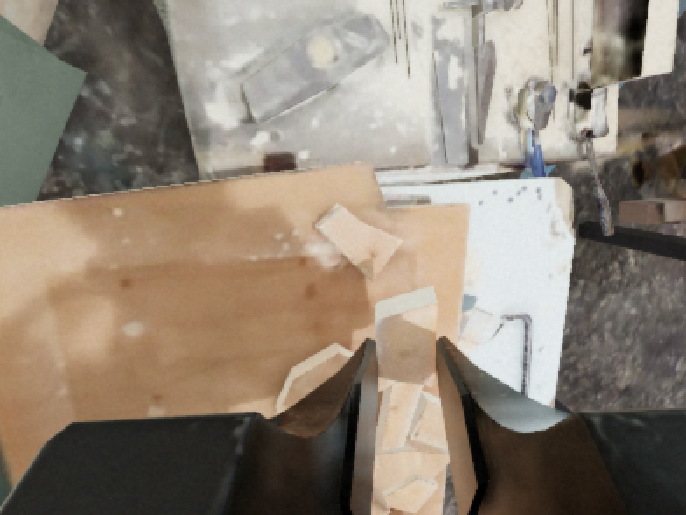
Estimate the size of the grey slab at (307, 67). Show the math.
True size ≈ 11.2 cm
Opposite edges: (248, 106), (379, 21)
Size in pixels = √((379 − 248)² + (106 − 21)²) = 156 px
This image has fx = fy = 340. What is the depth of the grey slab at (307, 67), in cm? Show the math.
Distance from the camera = focal length × true size ÷ size in pixels = 340 × 11.2 ÷ 156 = 24.4 cm
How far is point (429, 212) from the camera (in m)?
0.211
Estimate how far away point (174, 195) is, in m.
0.162
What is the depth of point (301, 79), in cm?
23.8
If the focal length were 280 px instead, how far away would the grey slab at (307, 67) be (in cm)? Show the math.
Distance from the camera = focal length × true size ÷ size in pixels = 280 × 11.2 ÷ 156 = 20.1 cm
